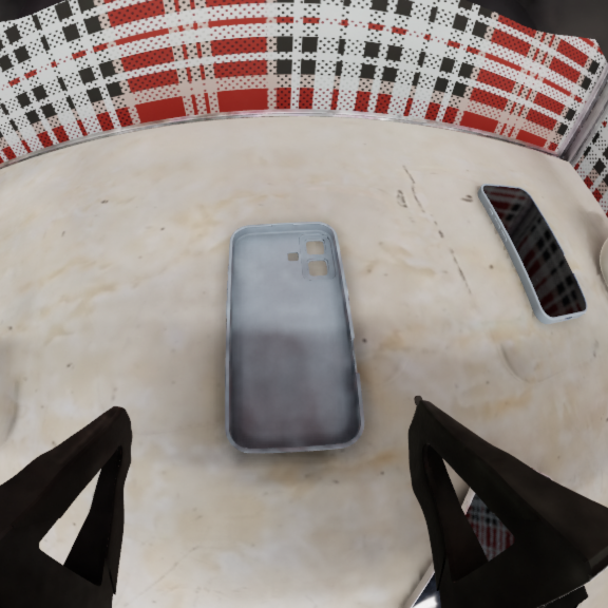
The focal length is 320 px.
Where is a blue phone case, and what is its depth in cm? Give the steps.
Pixel: (272, 317)
Edge pixels: (225, 339), (354, 335)
Apparent size = sqrt((354 - 225)^2 + (339 - 335)^2) = 129 px
Real size: about 7.4 cm
Depth = focal length * real size / apparent size = 320 * 7.4 / 129 = 18.4 cm
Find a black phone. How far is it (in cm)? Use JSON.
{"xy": [533, 250], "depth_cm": 21.4}
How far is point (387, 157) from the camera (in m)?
0.279
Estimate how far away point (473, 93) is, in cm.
32.7
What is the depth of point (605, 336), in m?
0.185
